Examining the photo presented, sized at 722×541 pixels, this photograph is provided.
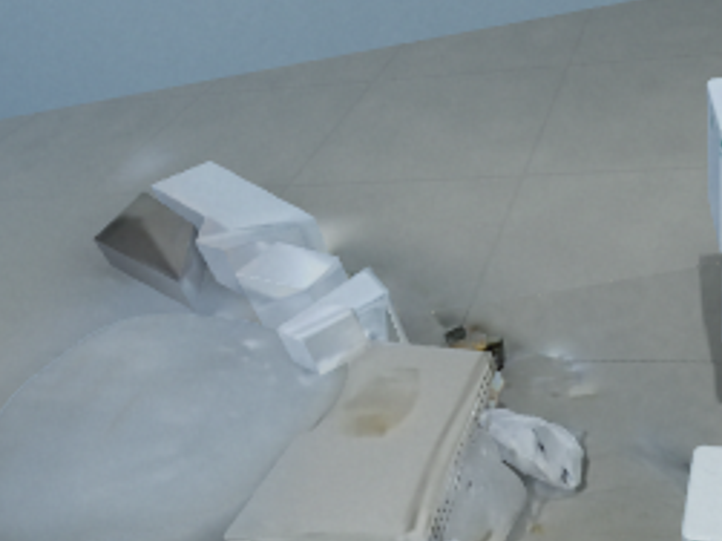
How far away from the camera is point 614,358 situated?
1531 millimetres

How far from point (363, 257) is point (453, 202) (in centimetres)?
32.3

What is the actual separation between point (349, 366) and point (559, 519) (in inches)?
20.40

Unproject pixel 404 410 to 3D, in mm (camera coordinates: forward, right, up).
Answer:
(1388, 86, -256)

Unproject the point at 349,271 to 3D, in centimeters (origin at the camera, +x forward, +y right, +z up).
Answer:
(212.6, -1.1, -0.9)

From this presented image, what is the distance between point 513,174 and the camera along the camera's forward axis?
7.540 feet

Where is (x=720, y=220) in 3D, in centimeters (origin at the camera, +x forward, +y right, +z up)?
(86.7, 44.2, 6.6)

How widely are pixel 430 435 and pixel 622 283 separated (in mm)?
698

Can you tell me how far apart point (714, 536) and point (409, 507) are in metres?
0.542

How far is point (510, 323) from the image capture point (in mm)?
1735

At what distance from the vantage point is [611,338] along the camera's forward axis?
5.198ft

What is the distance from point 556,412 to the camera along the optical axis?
1.463 metres

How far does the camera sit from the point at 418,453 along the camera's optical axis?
1289mm

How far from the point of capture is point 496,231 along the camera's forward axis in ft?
6.792

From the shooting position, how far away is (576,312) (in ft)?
5.551

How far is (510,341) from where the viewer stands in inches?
66.39
